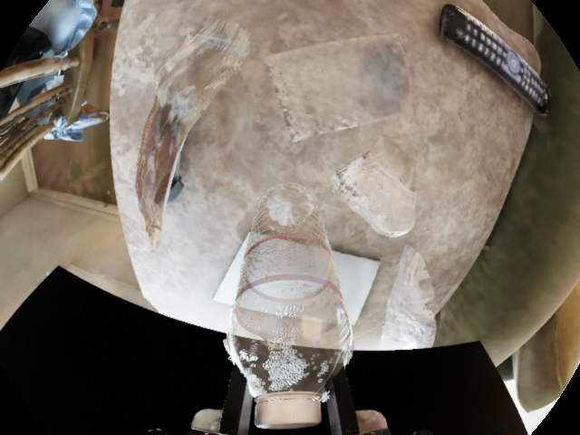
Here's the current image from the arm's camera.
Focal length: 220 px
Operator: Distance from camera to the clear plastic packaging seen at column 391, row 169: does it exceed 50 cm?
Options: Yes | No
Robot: No
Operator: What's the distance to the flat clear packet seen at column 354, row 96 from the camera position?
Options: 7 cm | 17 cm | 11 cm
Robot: 17 cm
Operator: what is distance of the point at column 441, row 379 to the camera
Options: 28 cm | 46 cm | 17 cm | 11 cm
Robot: 17 cm
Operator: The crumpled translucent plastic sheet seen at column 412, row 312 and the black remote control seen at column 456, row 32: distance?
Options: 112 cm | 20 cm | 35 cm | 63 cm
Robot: 35 cm
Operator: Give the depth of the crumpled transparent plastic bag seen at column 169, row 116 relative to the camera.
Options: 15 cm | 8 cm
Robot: 15 cm
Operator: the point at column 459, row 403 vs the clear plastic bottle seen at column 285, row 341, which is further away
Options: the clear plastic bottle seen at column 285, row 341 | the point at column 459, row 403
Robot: the point at column 459, row 403
